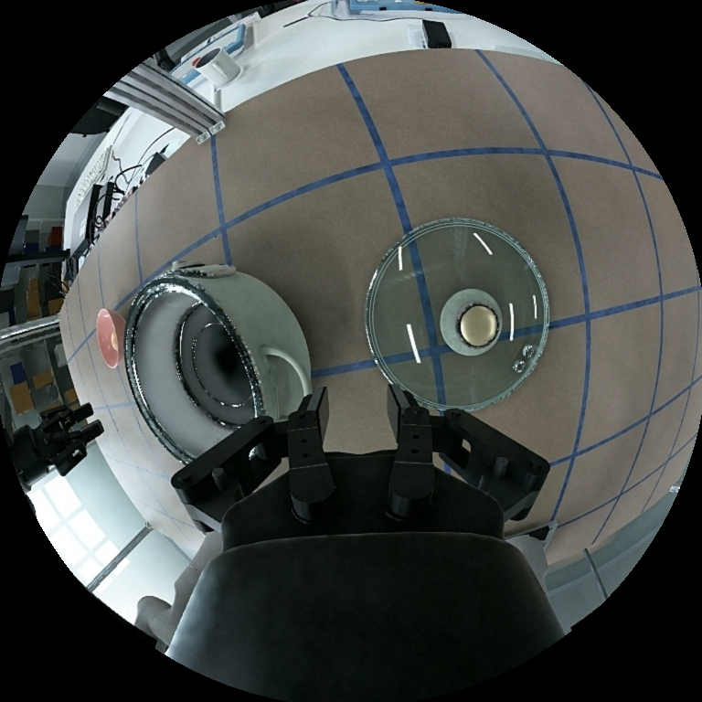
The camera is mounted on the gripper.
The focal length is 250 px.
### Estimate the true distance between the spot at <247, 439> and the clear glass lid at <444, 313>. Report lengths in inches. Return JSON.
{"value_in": 8.6}

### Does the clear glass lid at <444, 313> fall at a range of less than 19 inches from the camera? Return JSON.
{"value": true}

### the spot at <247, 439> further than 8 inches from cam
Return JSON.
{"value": false}

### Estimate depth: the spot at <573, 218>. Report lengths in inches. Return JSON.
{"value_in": 7.8}

